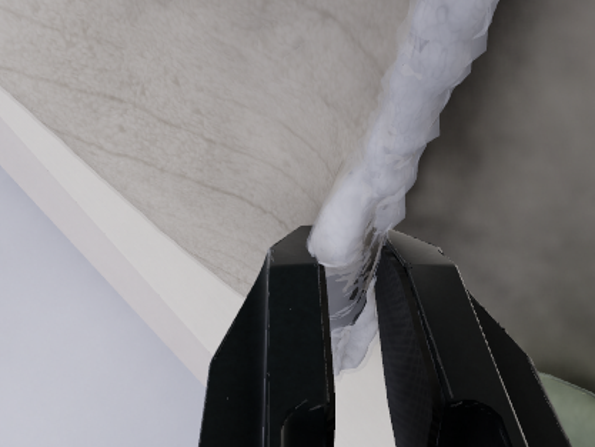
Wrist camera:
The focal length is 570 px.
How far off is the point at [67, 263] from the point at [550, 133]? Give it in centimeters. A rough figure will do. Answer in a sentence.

The segment joining the point at [550, 133] and the point at [67, 263] has a length of 58 cm.

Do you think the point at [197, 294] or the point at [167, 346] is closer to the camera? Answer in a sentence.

The nearer to the camera, of the point at [197, 294] and the point at [167, 346], is the point at [197, 294].

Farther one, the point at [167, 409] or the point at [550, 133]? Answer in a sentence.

Of the two, the point at [167, 409] and the point at [550, 133], the farther is the point at [167, 409].

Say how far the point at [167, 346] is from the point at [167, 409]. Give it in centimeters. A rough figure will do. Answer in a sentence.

distance from the point at [167, 346] to the point at [167, 409] is roughly 8 cm

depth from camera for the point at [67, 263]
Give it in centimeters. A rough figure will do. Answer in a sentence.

The point at [67, 263] has a depth from the camera of 59 cm.

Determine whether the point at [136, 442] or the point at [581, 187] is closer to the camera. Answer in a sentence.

Comparing the point at [136, 442] and the point at [581, 187], the smaller distance from the camera belongs to the point at [581, 187].

